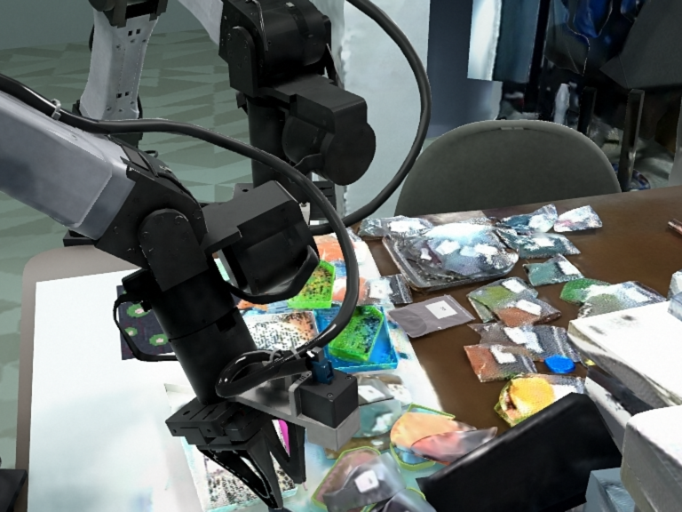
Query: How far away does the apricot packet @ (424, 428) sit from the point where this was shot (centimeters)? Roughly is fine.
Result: about 73 centimetres
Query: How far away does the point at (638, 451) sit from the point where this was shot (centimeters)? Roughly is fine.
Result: about 46 centimetres
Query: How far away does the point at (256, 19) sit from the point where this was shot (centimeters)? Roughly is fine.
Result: about 64 centimetres
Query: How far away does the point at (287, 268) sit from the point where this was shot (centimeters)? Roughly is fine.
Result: about 58 centimetres
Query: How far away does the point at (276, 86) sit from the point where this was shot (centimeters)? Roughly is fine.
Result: about 67 centimetres
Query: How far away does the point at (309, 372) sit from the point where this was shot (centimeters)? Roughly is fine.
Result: about 54 centimetres
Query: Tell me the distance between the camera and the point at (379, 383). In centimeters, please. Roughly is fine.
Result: about 79 centimetres
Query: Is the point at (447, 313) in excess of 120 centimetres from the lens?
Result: no
